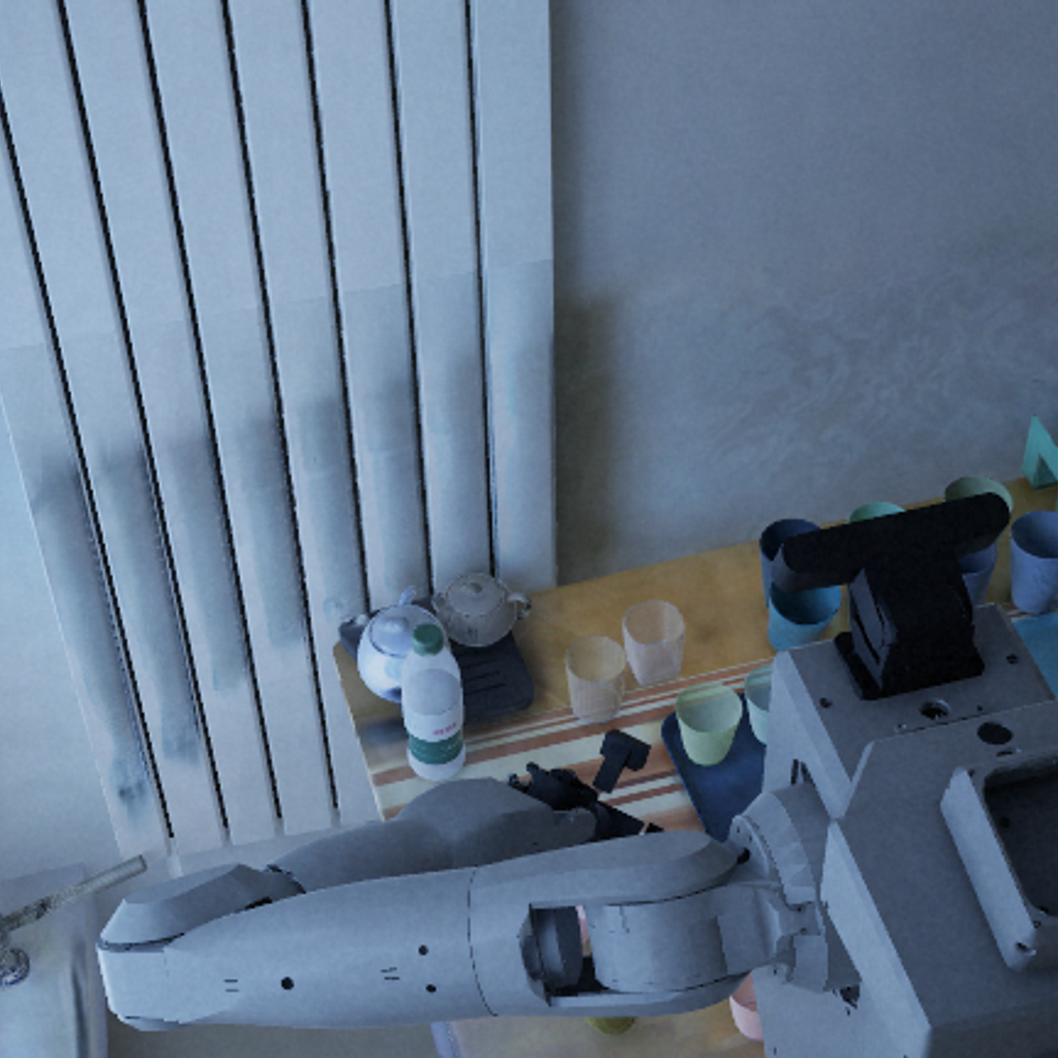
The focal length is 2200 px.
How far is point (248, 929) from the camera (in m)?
1.72
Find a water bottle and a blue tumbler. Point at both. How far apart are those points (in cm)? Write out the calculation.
Water bottle: at (437, 704), depth ≈ 237.5 cm
Blue tumbler: at (1051, 552), depth ≈ 258.8 cm
Difference across the image ≈ 74.5 cm
Depth difference = 258.8 − 237.5 = 21.3 cm
Straight-line distance = √(difference across the image² + depth difference²) = √(74.5² + 21.3²) = 77.5 cm
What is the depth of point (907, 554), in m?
1.61
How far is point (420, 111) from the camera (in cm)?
215.6
